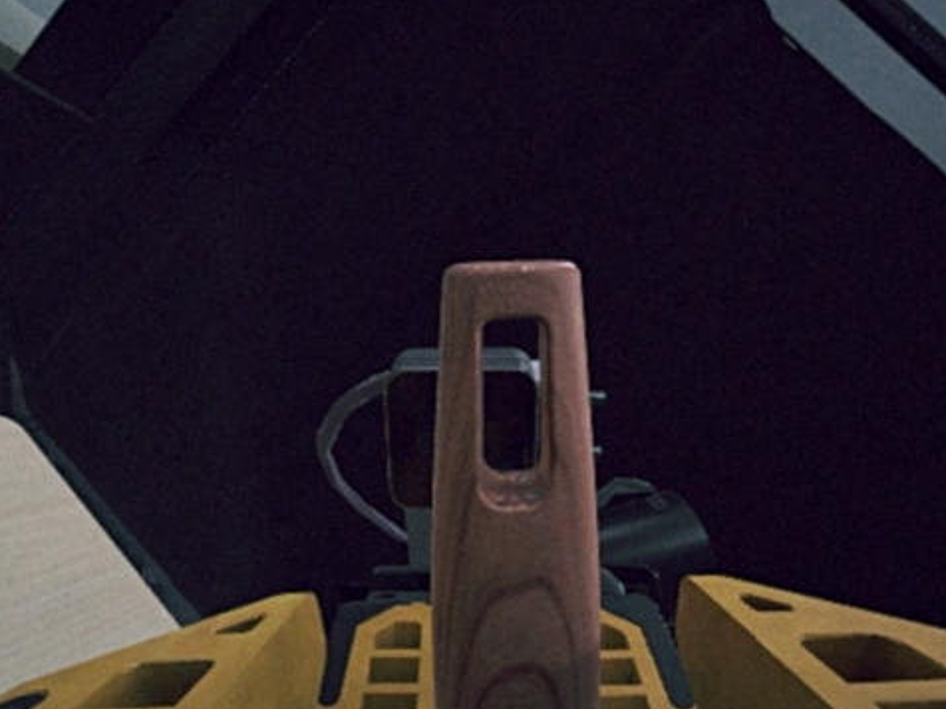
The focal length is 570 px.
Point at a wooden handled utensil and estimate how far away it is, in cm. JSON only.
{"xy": [481, 537], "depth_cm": 6.8}
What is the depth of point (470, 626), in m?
0.071
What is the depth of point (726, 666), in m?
0.074
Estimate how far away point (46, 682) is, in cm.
6.4
